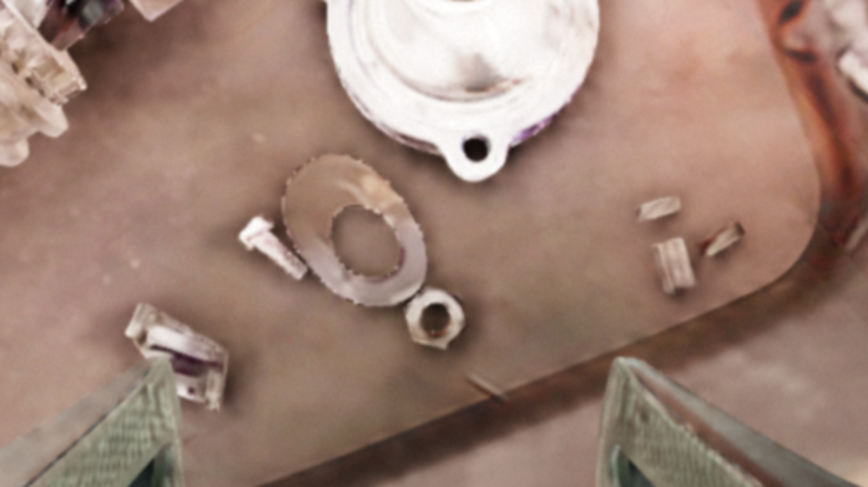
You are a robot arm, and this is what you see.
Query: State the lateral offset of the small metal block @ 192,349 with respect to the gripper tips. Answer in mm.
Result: 54mm to the left
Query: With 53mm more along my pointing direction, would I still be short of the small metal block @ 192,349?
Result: Yes
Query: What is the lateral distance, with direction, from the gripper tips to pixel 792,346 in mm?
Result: 111mm to the right
